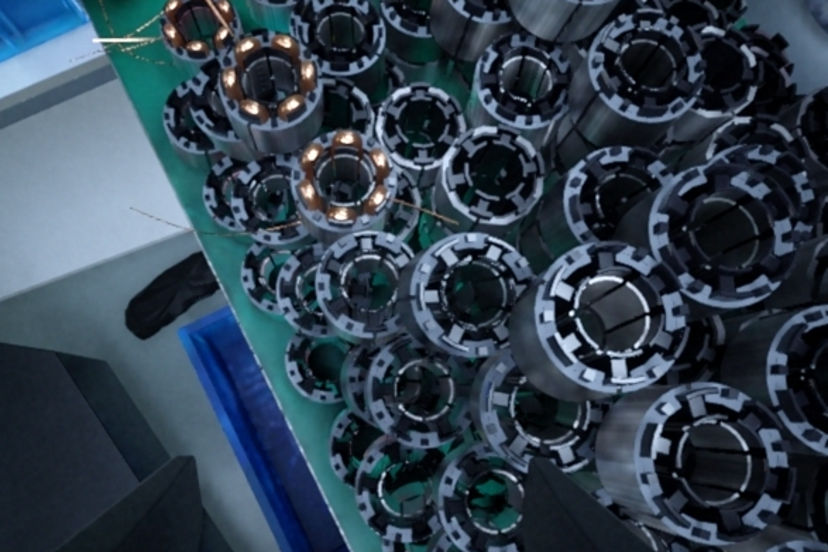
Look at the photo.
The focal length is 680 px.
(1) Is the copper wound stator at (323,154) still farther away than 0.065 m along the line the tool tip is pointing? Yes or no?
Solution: Yes.
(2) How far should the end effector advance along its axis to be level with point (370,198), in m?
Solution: 0.135 m along the approach axis.
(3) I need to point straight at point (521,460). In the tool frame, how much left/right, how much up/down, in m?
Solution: Move 0.042 m to the right and 0.048 m down.
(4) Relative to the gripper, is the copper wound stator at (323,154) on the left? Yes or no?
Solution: Yes.
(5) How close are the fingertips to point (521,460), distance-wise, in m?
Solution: The fingertips are 0.088 m from point (521,460).
